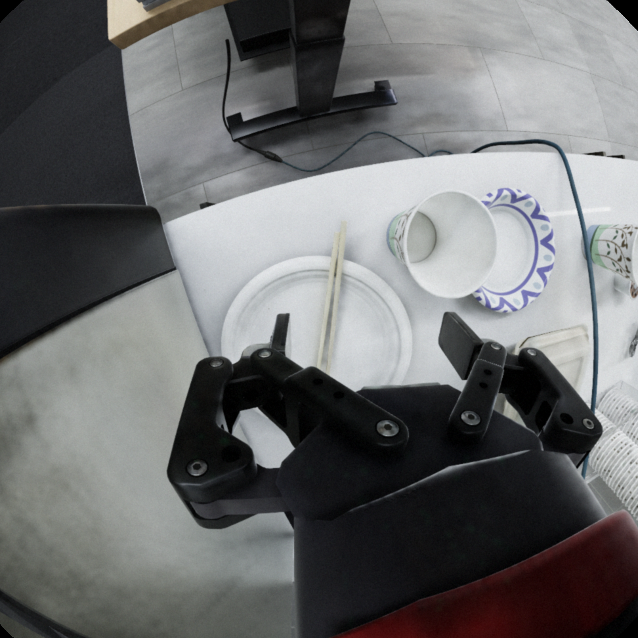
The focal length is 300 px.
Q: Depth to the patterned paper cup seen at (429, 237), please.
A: Approximately 31.9 cm
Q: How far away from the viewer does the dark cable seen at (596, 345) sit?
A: Approximately 26.2 cm
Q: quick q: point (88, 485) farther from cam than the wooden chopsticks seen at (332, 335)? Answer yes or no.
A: No
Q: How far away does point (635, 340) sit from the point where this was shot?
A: Approximately 36.5 cm
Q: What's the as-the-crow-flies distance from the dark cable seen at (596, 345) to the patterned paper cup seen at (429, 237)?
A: Approximately 26.2 cm
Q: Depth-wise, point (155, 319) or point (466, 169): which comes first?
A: Point (155, 319)
